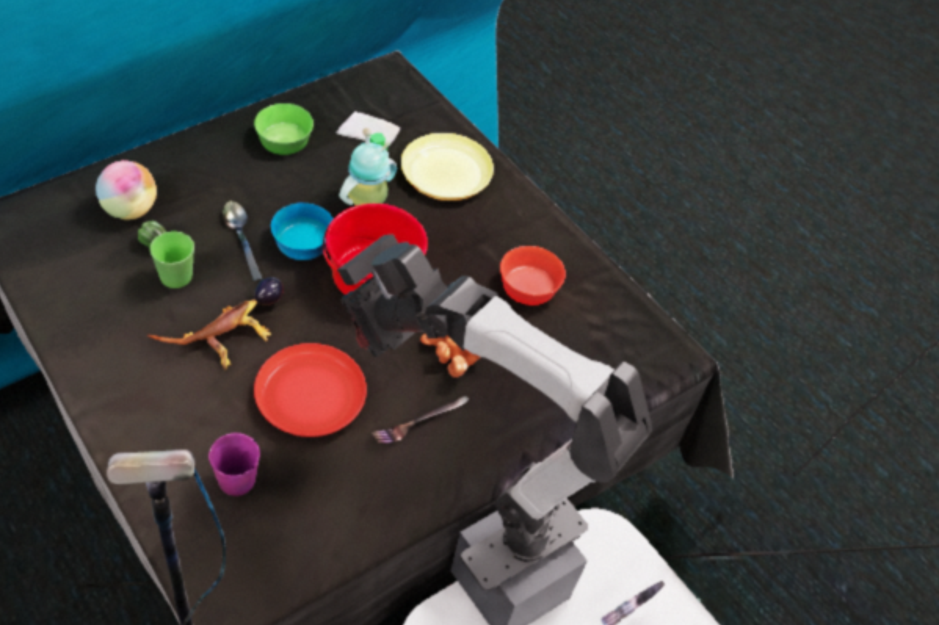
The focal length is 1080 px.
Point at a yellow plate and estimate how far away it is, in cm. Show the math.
Pixel: (460, 155)
Edge pixels: (401, 166), (493, 166)
Size in the image = 493 − 401 = 92 px
Real size ≈ 18.3 cm
Depth = focal length × real size ÷ size in the image = 1080 × 18.3 ÷ 92 = 214.8 cm
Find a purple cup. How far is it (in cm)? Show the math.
Pixel: (237, 448)
Edge pixels: (227, 434), (247, 493)
Size in the image = √((247 − 227)² + (493 − 434)²) = 62 px
Real size ≈ 9.6 cm
Depth = focal length × real size ÷ size in the image = 1080 × 9.6 ÷ 62 = 167.2 cm
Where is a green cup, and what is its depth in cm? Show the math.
Pixel: (181, 248)
Edge pixels: (172, 231), (172, 287)
Size in the image = 287 − 231 = 56 px
Real size ≈ 9.9 cm
Depth = focal length × real size ÷ size in the image = 1080 × 9.9 ÷ 56 = 190.9 cm
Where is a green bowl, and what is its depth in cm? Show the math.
Pixel: (289, 126)
Edge pixels: (255, 129), (311, 129)
Size in the image = 311 − 255 = 56 px
Real size ≈ 11.2 cm
Depth = focal length × real size ÷ size in the image = 1080 × 11.2 ÷ 56 = 216.0 cm
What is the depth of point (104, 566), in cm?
217.8
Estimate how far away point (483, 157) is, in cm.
216.0
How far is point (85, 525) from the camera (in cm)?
223.1
